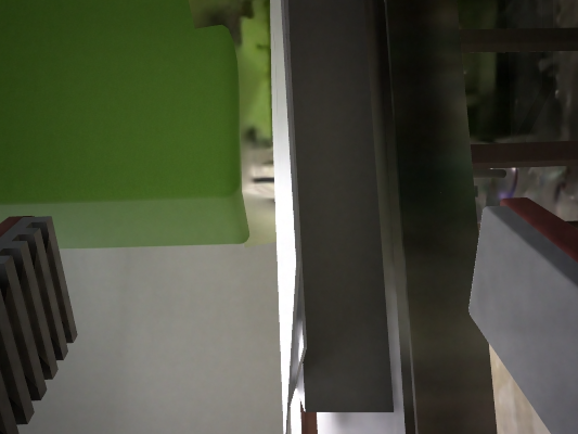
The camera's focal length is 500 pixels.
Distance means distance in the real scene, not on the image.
Measured point to point, the spot at pixel (367, 215) and the spot at pixel (12, 319) are 12.2cm apart.
The z-distance from the camera to the spot at pixel (358, 234) is 16.3cm.
The distance separating the spot at pixel (310, 153) and the spot at pixel (341, 179) is roughly 1.4cm.
Seen from the camera, the spot at pixel (367, 215) lies at a depth of 16.5cm.
From the spot at pixel (358, 234) to the spot at pixel (33, 346) it is 11.6cm.
The distance between the camera and the spot at pixel (33, 346) comes out to 6.2cm.
In this photo, of the spot at pixel (61, 294) and the spot at pixel (341, 179), the one closer to the camera is the spot at pixel (61, 294).
